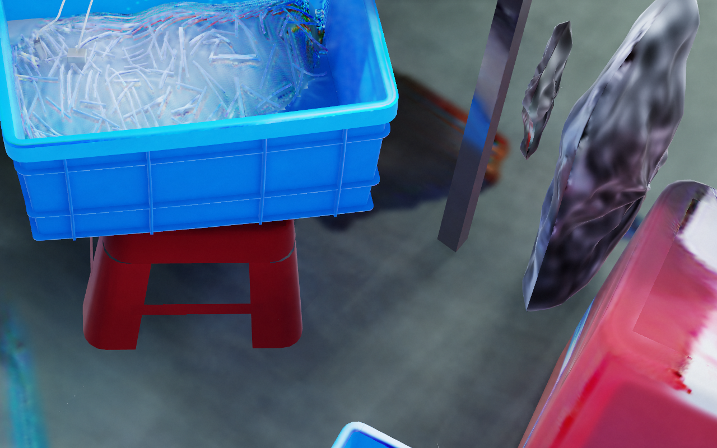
**What is the distance between the camera and the blue plastic crate seen at (159, 177)? No need to be exact. Answer in a sentence.**
The blue plastic crate seen at (159, 177) is at a depth of 3.4m.

**distance camera the point at (683, 363)
No need to be exact. Answer in a sentence.**
The distance from the camera to the point at (683, 363) is 3.1m.

**Could you estimate how far the grey component seen at (78, 57) is from the camera? No need to be exact. Answer in a sentence.**
In this image, the depth of the grey component seen at (78, 57) is roughly 3.5m.

**Depth reading at the point at (595, 130)? No need to be exact. Answer in a sentence.**
The distance between the camera and the point at (595, 130) comes out to 3.3m.

**6m: is the point at (178, 131) farther than that from the camera? (yes/no)**
no

**Depth reading at the point at (385, 79)? No need to be exact. Answer in a sentence.**
In camera coordinates, the point at (385, 79) has a depth of 3.4m.

